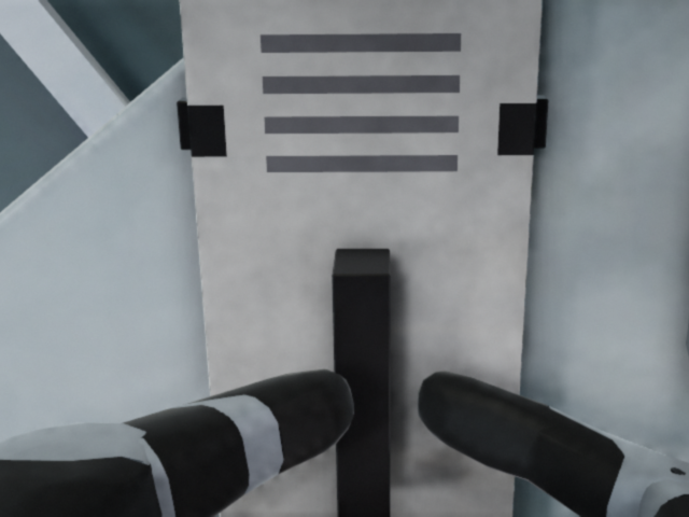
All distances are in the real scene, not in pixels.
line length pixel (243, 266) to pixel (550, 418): 67 mm.
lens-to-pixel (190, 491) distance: 106 mm.
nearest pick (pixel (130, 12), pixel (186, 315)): Pixel (186, 315).
